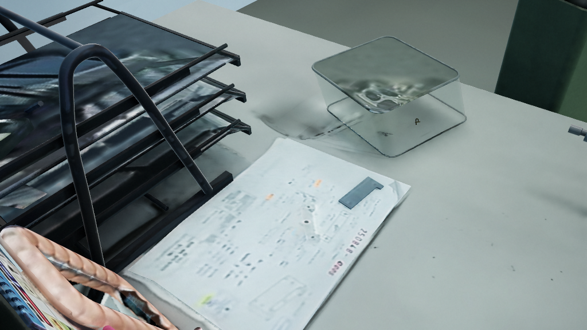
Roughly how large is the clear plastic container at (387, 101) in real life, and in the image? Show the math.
Real size ≈ 20.3 cm
Opposite edges: (334, 117), (457, 70)
Size in the image = √((457 - 334)² + (117 - 70)²) = 132 px
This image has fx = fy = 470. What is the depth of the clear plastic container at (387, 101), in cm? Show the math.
Depth = focal length · real size / size in the image = 470 · 20.3 / 132 = 72.3 cm
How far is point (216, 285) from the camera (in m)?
0.550
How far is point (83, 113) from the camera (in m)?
0.532
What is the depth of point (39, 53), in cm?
65.4
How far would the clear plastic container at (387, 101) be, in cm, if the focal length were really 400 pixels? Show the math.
Depth = focal length · real size / size in the image = 400 · 20.3 / 132 = 61.5 cm
